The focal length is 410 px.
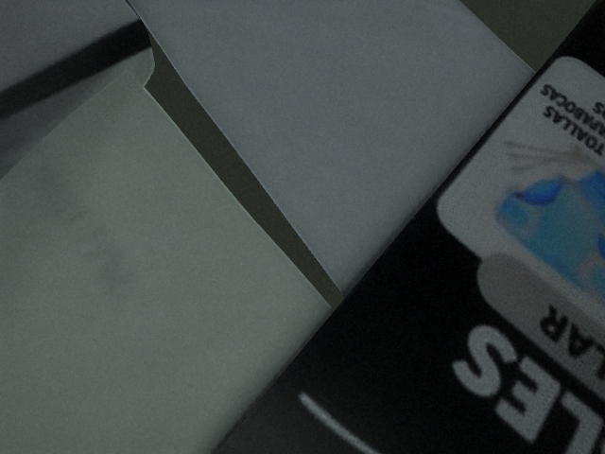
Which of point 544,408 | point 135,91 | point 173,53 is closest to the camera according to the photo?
point 544,408

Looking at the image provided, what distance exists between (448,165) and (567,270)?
5.5cm

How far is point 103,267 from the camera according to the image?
0.360ft

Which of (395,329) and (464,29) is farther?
(464,29)

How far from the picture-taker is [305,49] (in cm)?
17.9

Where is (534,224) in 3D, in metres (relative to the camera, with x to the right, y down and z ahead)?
(0.083, -0.001, 0.148)

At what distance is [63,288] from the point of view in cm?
10.3

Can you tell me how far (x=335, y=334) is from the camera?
11.9cm

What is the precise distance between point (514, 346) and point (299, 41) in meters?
0.145

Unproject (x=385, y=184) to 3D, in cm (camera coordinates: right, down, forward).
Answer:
(3.1, -1.6, 15.3)

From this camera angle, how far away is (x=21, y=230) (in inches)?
4.21

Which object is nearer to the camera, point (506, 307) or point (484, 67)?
point (506, 307)

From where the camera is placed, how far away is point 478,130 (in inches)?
6.70

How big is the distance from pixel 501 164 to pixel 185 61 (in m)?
0.131

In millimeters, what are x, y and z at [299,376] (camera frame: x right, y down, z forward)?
(-1, 41, 113)

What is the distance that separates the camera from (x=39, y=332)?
9.7 cm

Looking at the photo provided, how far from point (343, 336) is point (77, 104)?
0.124 metres

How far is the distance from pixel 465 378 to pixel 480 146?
0.087m

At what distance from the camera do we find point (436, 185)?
0.156 meters

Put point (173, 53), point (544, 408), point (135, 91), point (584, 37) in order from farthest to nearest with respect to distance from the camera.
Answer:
point (584, 37)
point (173, 53)
point (135, 91)
point (544, 408)

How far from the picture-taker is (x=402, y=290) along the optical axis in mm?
129

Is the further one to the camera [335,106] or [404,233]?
[335,106]

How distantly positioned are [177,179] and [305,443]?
8.7 cm
